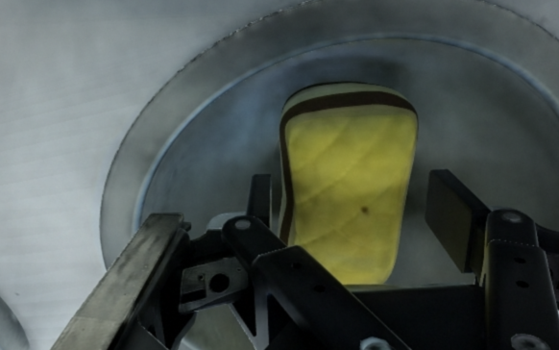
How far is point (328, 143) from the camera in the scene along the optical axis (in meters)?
0.149

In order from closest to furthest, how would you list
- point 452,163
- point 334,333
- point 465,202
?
point 334,333 < point 465,202 < point 452,163

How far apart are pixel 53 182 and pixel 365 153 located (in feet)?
0.319

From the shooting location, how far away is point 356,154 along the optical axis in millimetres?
149

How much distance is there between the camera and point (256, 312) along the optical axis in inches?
4.21

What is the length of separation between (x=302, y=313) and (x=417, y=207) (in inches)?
5.30

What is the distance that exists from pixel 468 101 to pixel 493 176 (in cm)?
3.4

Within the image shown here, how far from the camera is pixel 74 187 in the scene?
127 millimetres

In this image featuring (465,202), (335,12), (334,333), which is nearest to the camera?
(334,333)

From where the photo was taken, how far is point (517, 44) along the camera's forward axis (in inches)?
4.36

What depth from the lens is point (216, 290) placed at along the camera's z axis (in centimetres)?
12.0

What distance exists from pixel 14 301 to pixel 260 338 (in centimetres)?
9.5

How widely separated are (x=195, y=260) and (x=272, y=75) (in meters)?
0.074

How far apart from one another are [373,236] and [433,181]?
30 millimetres

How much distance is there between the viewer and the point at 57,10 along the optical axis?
0.331ft

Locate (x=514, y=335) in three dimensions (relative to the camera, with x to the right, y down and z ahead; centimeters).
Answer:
(4.0, 2.8, 7.6)

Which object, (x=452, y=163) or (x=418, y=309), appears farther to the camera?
(x=452, y=163)

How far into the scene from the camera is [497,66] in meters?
0.125

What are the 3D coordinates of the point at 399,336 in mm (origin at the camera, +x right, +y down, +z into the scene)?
(23, 31, 85)

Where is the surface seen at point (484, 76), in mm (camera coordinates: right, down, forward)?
(65, -31, 141)

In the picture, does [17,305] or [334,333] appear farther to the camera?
[17,305]

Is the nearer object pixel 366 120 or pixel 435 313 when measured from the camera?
pixel 435 313

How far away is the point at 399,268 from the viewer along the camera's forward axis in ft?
0.679
